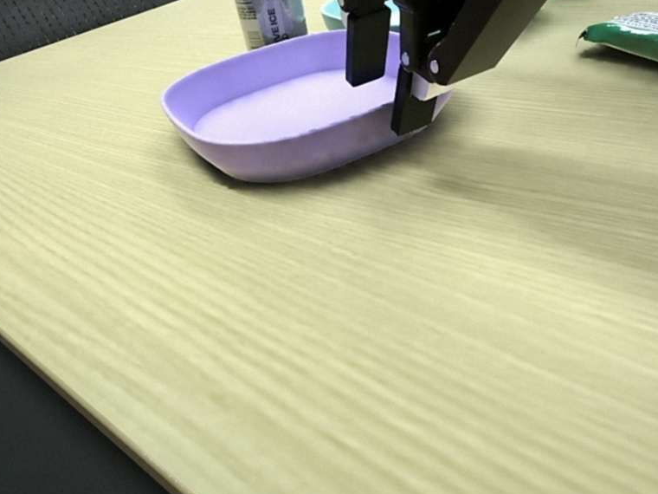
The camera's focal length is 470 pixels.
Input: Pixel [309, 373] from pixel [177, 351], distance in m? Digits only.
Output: 0.055
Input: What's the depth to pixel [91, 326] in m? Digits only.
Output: 0.198
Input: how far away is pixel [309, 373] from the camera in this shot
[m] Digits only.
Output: 0.160
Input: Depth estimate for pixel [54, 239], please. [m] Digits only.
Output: 0.262
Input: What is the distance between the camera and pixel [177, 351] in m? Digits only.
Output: 0.178
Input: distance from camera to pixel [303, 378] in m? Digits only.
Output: 0.158
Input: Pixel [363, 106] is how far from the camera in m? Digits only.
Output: 0.330
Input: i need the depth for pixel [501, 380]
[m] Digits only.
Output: 0.145
